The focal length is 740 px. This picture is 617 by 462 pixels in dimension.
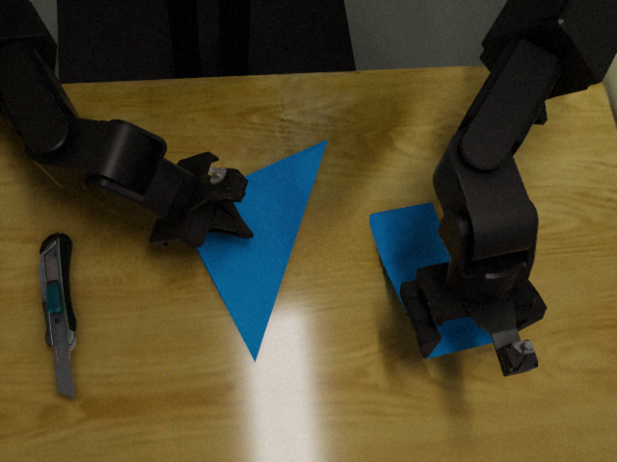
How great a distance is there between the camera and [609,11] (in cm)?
70.4

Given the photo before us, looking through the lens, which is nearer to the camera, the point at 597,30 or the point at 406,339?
the point at 597,30

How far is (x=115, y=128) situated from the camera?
71.9cm

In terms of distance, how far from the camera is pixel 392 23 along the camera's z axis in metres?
1.890

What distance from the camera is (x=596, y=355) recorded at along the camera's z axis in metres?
0.870

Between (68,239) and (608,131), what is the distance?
2.295ft

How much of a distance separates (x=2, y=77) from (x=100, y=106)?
0.168m

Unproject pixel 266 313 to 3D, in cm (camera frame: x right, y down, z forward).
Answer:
(-4.8, 9.4, 84.3)

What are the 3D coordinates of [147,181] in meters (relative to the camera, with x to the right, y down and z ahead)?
(-0.160, -0.050, 0.735)

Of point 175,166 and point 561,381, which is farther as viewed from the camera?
point 561,381

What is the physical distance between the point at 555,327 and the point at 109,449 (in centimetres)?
52.7

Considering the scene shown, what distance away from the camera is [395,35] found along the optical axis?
1.879 meters

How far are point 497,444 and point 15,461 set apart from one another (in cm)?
51.9

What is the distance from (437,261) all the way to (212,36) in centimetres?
87.9

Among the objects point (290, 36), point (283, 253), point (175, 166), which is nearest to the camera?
point (175, 166)

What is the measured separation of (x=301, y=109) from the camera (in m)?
0.939

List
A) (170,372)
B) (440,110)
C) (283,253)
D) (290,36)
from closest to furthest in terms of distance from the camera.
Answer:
1. (170,372)
2. (283,253)
3. (440,110)
4. (290,36)

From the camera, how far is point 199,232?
758 millimetres

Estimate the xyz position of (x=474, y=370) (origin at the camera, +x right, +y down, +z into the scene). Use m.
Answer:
(0.192, 0.161, 0.849)

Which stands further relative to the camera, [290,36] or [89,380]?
[290,36]

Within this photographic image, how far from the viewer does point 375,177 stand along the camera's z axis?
0.918 metres

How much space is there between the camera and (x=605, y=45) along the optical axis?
2.290 feet

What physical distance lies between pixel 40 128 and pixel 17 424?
31.4 centimetres
